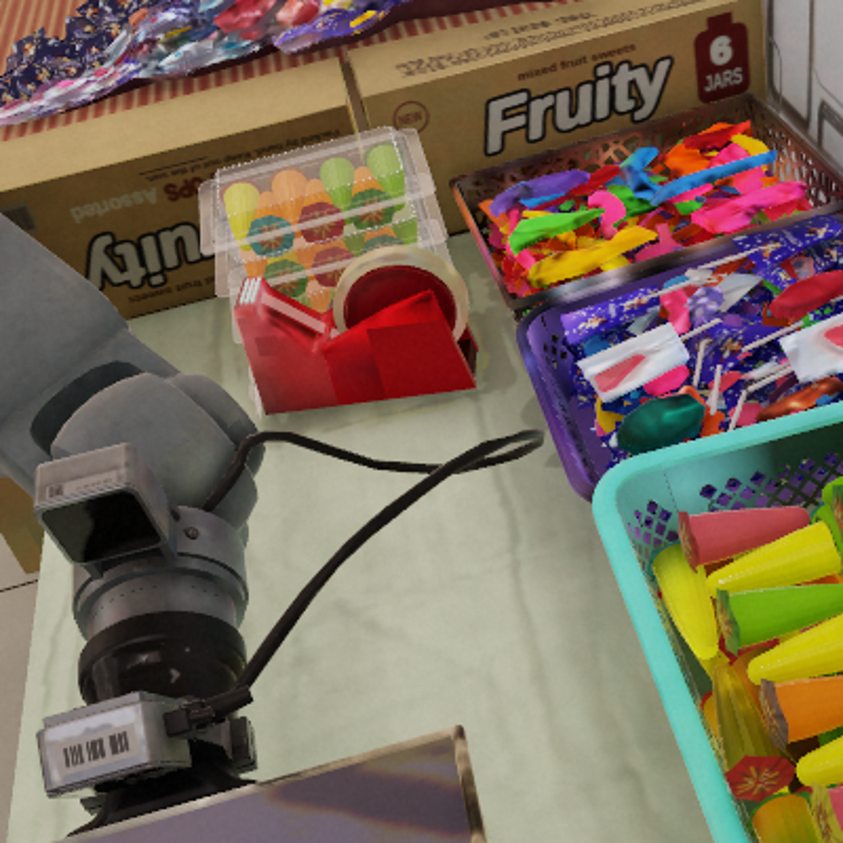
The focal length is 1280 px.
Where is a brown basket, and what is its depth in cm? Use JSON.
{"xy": [664, 125], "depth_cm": 103.0}
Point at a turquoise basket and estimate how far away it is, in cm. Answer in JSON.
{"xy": [669, 669], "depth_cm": 59.1}
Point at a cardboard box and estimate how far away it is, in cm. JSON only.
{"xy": [152, 93], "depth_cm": 106.3}
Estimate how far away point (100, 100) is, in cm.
106.7
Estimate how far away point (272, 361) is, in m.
0.90
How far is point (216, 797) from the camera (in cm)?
36.6
